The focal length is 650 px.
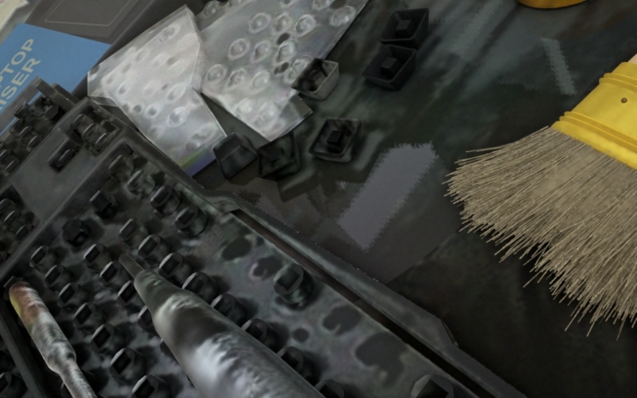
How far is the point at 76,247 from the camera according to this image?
0.304 meters

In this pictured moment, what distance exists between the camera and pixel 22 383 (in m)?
0.263

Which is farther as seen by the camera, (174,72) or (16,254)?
(174,72)

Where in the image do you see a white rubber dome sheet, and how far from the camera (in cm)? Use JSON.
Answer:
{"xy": [171, 100], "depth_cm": 32.8}

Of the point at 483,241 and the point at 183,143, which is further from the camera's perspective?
the point at 183,143

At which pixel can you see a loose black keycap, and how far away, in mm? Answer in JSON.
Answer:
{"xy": [229, 163], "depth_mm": 278}

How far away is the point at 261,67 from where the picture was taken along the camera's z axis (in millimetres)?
314

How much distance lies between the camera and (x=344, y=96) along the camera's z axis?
274mm

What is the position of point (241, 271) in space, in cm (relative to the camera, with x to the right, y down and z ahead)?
(-2.8, 2.7, 23.8)

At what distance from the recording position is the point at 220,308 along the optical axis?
0.222m

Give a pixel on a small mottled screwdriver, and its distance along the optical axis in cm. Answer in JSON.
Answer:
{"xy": [32, 303], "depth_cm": 26.6}

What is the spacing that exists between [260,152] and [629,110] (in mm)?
141

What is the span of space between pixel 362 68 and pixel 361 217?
3.17 inches

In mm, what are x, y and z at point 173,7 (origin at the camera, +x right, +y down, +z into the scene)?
(-95, -124, 420)

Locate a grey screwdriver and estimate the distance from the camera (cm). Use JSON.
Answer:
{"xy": [206, 346], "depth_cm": 18.6}

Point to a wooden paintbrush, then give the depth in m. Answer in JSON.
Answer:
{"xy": [576, 160], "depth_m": 0.181}

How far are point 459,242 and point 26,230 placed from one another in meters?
0.227

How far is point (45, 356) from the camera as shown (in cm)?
24.1

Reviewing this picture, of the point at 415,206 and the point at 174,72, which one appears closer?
the point at 415,206

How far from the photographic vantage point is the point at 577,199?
6.74 inches

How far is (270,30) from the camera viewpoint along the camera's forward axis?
33.0 cm

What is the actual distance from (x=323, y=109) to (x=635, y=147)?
0.135m
